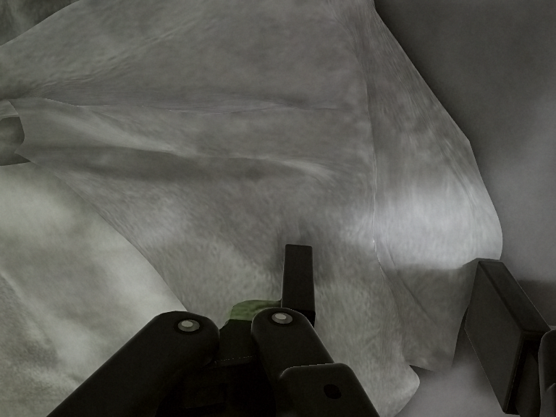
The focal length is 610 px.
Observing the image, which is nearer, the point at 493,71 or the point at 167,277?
the point at 493,71

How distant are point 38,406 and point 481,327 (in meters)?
0.15

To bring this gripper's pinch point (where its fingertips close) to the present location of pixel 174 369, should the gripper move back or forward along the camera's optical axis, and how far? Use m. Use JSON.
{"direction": "back", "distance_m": 0.064}

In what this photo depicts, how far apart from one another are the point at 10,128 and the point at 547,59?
0.498 ft

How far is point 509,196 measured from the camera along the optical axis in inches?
6.39

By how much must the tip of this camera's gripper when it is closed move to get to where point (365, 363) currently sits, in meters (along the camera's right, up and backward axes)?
(-0.005, -0.026, -0.011)

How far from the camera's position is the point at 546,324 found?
133mm

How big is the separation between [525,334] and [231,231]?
80 mm

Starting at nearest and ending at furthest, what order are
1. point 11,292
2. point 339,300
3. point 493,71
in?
1. point 493,71
2. point 339,300
3. point 11,292

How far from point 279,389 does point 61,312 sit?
116 millimetres

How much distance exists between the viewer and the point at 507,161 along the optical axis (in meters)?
0.16

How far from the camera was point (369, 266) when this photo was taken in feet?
0.55

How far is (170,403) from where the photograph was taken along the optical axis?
0.12m

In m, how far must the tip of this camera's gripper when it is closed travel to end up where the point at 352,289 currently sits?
0.01

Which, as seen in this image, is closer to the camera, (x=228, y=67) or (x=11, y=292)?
(x=228, y=67)

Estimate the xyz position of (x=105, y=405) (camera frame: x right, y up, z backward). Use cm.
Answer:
(-2.7, -3.1, -9.5)

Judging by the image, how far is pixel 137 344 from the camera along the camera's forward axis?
111mm

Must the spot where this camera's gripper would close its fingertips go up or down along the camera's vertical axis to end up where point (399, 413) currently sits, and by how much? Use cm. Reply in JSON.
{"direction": "down", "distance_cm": 4.5}

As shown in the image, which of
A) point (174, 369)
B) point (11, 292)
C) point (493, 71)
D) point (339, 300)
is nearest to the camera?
point (174, 369)

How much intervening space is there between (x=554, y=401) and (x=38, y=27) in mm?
151

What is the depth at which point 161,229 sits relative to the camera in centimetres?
17.4

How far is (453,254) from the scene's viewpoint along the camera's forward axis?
167 mm

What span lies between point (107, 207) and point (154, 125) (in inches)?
1.20

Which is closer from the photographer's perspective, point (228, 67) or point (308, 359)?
point (308, 359)

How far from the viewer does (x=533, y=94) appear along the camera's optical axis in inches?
6.01

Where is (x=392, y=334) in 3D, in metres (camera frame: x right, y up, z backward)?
(0.033, -0.037, -0.178)

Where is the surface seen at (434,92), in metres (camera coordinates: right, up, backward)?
(0.041, 0.031, -0.161)
